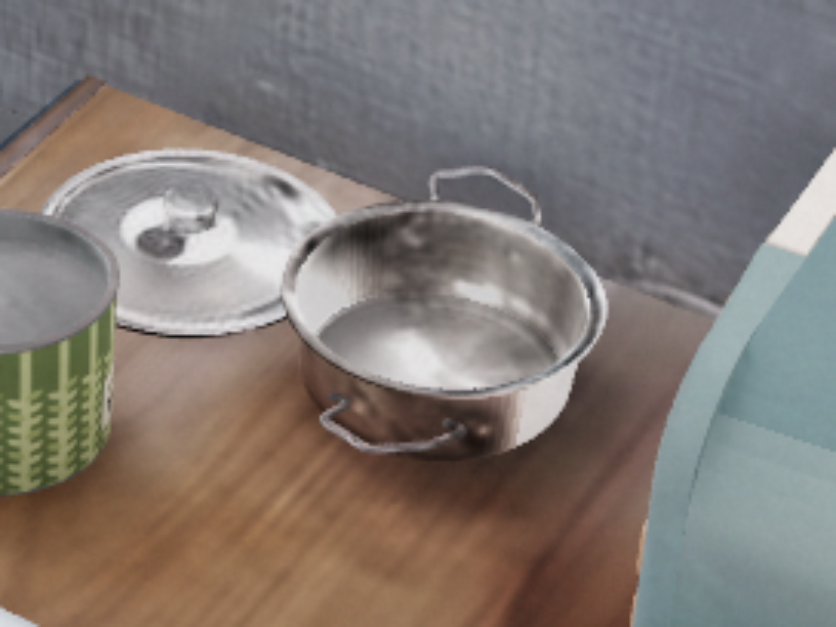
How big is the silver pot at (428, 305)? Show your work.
Physical size ~ 9.1 cm
Edges: (304, 387), (583, 259)
Apparent size = sqrt((583 - 304)**2 + (387 - 259)**2) = 307 px
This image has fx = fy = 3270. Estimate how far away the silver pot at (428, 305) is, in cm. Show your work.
Distance = focal length * physical size / apparent size = 3270 * 9.1 / 307 = 96.9 cm
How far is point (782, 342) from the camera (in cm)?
73.3
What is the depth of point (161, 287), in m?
0.970
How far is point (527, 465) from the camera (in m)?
0.926
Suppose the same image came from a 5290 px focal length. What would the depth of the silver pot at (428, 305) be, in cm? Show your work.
Distance = focal length * physical size / apparent size = 5290 * 9.1 / 307 = 156.8 cm
